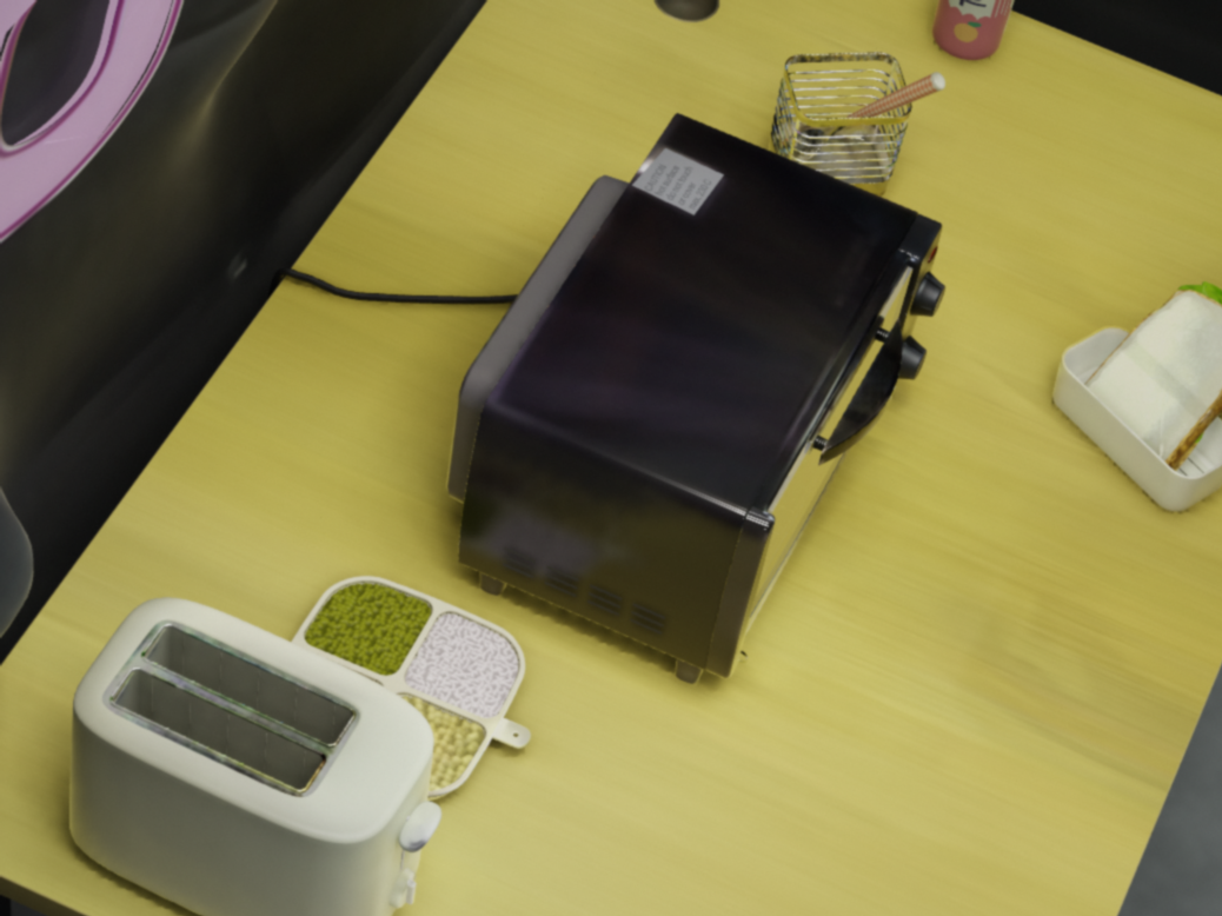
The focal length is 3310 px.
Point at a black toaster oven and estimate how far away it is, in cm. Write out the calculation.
Location: (749, 342)
Edge pixels: (554, 604), (814, 169)
Size in the image = sqrt((814 - 554)**2 + (604 - 169)**2) = 507 px
Actual size ~ 38.8 cm
Depth = focal length * actual size / size in the image = 3310 * 38.8 / 507 = 253.3 cm
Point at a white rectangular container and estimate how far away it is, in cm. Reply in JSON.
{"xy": [1200, 468], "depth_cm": 265.9}
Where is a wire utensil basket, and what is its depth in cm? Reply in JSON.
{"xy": [868, 171], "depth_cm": 280.3}
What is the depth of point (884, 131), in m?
2.795
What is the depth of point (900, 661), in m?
2.498
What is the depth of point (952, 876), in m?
2.388
